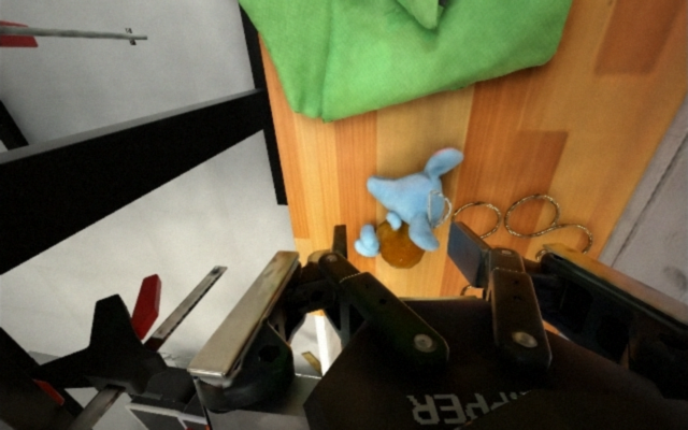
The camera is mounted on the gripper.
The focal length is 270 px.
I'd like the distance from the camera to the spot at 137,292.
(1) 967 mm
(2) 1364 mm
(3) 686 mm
2
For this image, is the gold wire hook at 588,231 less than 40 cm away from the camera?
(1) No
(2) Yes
2
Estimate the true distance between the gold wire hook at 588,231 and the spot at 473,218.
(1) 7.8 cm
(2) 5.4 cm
1
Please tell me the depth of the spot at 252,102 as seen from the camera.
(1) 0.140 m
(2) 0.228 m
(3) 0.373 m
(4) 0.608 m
4
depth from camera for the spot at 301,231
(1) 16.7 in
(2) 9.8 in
2
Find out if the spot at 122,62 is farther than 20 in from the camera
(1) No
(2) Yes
2
